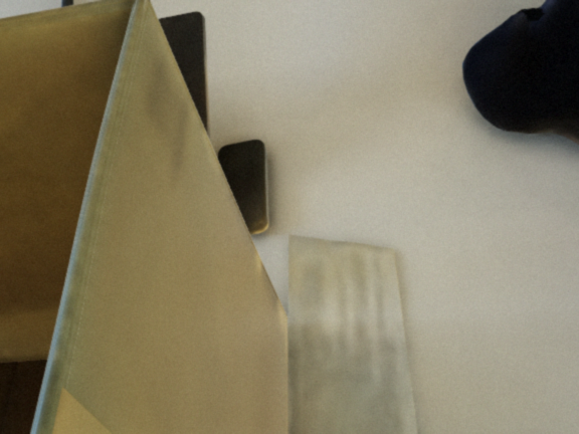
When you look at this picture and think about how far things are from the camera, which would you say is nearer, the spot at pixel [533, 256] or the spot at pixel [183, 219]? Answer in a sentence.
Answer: Looking at the spot at pixel [533, 256] and the spot at pixel [183, 219], the camera sits closer to the spot at pixel [183, 219].
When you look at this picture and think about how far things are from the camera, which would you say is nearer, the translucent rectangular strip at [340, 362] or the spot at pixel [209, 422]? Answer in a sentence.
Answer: Looking at the translucent rectangular strip at [340, 362] and the spot at pixel [209, 422], the camera sits closer to the spot at pixel [209, 422].
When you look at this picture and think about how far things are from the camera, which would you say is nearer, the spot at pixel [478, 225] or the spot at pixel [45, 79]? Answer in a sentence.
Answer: Looking at the spot at pixel [478, 225] and the spot at pixel [45, 79], the camera sits closer to the spot at pixel [45, 79].
